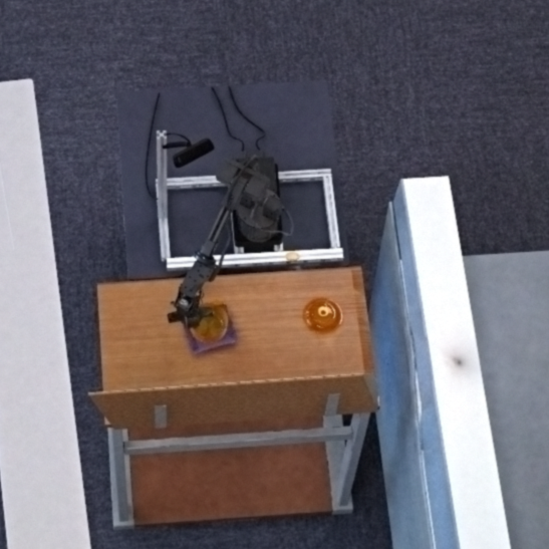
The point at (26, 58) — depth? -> 5.19 m
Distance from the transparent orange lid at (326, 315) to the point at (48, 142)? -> 1.33 m
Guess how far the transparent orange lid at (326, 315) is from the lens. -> 4.07 m
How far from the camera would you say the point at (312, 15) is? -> 5.30 m
